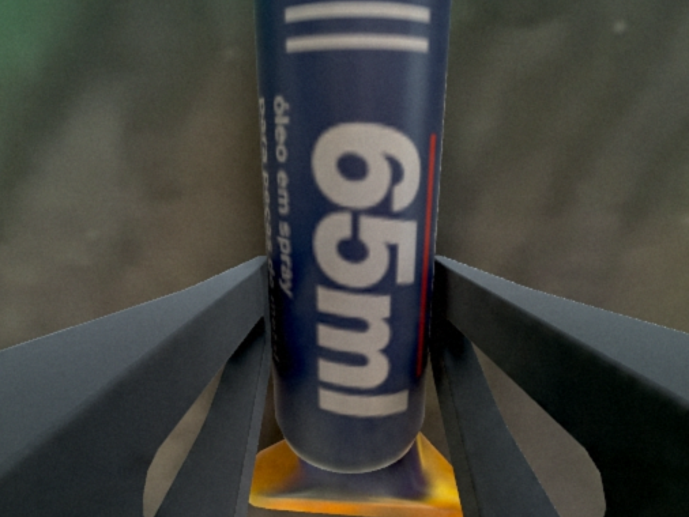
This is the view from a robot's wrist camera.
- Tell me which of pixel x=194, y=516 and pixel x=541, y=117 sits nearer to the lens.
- Pixel x=194, y=516.
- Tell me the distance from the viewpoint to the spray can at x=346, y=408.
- About 80 mm.
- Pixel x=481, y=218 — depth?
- About 108 mm.
